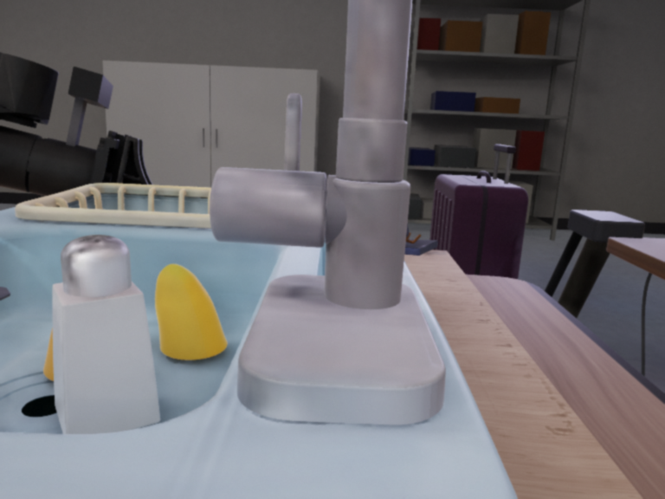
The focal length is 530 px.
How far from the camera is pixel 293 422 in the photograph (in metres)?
0.124

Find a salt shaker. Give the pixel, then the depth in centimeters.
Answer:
(84, 301), 19.1 centimeters

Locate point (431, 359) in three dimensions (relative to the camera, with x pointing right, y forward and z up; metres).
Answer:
(0.026, 0.137, -0.029)

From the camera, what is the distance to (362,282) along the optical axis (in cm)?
16.9

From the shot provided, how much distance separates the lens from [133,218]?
322mm

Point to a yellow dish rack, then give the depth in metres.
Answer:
[39, 208], 0.323 metres

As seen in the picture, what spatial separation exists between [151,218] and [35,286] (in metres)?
0.081

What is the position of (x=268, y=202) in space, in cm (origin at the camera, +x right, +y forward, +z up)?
(-2.0, 16.4, 1.5)

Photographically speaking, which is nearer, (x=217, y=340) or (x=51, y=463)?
(x=51, y=463)

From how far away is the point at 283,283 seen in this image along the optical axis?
193 millimetres

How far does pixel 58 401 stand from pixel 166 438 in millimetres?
120

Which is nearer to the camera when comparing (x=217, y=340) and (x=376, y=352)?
(x=376, y=352)

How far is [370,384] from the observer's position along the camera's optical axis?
12.2 cm

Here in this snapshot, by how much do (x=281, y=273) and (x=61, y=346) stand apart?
0.094 m

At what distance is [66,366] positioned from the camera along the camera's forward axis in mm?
190

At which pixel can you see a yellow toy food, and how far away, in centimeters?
(182, 318), 26.6 centimeters

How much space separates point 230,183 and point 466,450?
4.05 inches

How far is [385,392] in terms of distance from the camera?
122mm

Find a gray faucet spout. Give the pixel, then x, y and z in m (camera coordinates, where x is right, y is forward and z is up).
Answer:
(376, 30), at (0.013, 0.154, 0.064)

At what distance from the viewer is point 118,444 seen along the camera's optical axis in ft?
0.371

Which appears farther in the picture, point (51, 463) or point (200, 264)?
point (200, 264)
